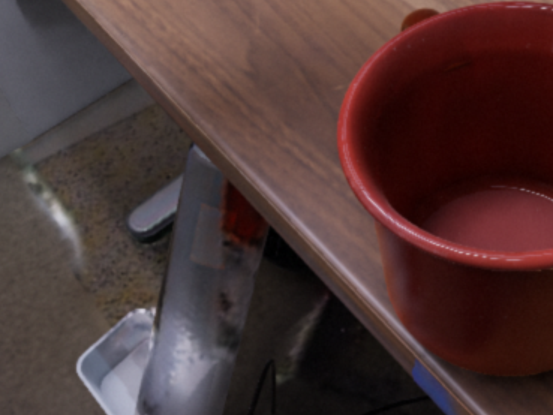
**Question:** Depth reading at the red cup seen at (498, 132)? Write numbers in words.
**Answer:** two hundred ninety-seven millimetres

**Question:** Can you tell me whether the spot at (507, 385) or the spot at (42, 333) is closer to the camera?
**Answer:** the spot at (507, 385)

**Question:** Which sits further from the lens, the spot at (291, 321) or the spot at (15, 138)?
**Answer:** the spot at (15, 138)

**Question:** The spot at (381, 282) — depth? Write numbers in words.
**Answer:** three hundred eight millimetres

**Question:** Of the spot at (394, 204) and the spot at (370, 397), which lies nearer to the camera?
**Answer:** the spot at (394, 204)

